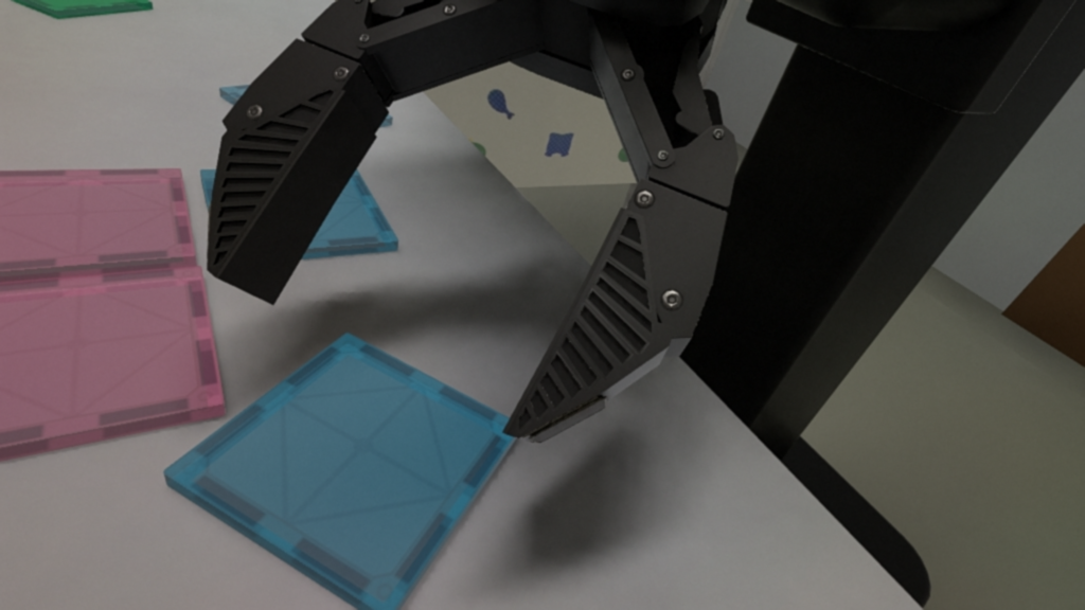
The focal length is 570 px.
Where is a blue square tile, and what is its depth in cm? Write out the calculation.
Location: (361, 426)
Endpoints: (274, 555), (401, 360)
Apparent span = sqrt((401 - 274)**2 + (555 - 360)**2) = 233 px
True span ~ 7.6 cm
Depth = focal length * true span / apparent span = 570 * 7.6 / 233 = 18.6 cm
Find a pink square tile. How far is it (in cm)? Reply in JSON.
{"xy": [54, 336], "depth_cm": 18.2}
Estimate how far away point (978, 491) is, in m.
1.356
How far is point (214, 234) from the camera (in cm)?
15.7
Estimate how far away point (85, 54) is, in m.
0.361
